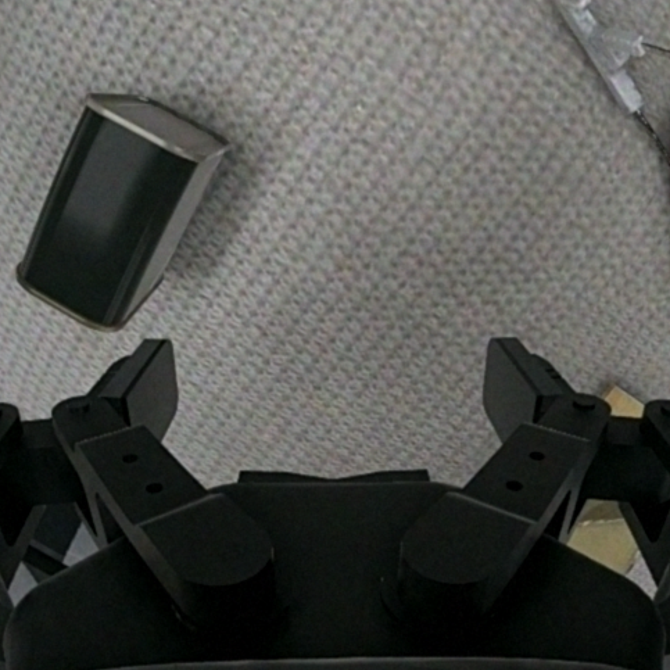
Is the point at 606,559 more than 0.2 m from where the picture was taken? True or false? true
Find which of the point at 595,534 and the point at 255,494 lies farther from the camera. the point at 595,534
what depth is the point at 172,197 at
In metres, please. ~0.198 m
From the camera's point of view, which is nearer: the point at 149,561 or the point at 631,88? the point at 149,561
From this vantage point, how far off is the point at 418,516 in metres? ~0.077 m
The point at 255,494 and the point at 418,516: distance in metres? ~0.025 m
